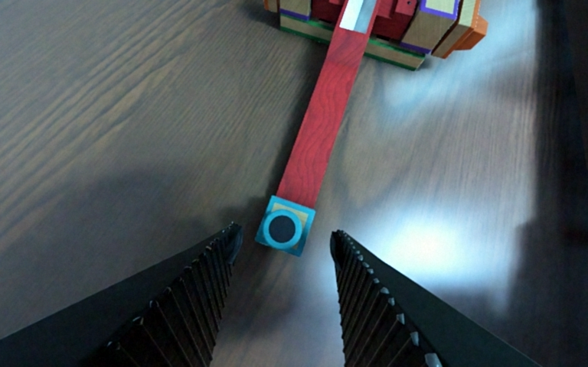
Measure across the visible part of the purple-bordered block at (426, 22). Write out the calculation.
True size: about 3.5 cm
Edges: (412, 16), (447, 32)
Size in the image = sqrt((447 - 412)^2 + (32 - 16)^2) = 38 px
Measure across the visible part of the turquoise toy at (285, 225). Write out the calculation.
True size: about 3.1 cm
Edges: (263, 217), (307, 234)
Size in the image = sqrt((307 - 263)^2 + (234 - 217)^2) = 47 px
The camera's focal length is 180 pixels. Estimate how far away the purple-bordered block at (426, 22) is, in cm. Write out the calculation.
Distance = focal length * true size / size in the image = 180 * 3.5 / 38 = 16.6 cm
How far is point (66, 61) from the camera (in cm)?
17.5
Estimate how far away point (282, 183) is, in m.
0.136
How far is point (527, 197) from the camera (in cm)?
16.4
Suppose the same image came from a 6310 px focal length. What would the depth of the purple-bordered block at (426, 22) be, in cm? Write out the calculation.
Distance = focal length * true size / size in the image = 6310 * 3.5 / 38 = 581.2 cm
